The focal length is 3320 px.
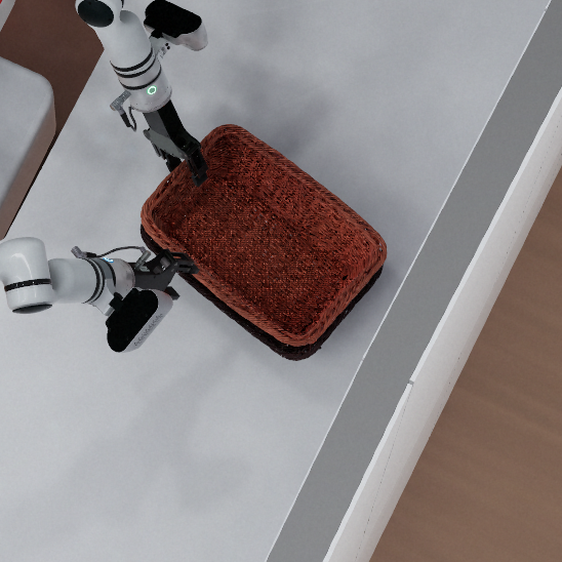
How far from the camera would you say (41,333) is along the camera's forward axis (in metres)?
4.51

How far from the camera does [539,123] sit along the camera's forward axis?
3.28 meters

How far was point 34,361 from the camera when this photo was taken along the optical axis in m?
4.50

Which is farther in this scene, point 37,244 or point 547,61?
point 37,244

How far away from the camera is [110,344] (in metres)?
4.14

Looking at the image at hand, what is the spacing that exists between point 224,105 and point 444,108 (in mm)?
307

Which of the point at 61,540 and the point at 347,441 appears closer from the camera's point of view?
the point at 347,441

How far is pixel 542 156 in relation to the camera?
3.60m

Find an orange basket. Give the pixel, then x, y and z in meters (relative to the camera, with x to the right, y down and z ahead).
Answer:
(228, 287), at (-0.071, 0.009, 4.444)

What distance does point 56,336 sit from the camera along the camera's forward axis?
14.799 ft

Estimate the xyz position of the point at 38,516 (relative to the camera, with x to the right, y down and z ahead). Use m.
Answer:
(-0.325, 0.315, 4.448)

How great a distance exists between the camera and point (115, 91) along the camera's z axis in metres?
4.60

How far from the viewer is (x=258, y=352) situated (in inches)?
177.76

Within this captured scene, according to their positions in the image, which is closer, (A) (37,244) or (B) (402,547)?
(A) (37,244)

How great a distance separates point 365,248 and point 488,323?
88.7 cm

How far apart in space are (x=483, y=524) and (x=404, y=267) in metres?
0.79

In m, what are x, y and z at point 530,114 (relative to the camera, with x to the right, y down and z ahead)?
(0.247, -0.165, 3.280)

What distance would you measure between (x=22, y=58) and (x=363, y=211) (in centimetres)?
101.0
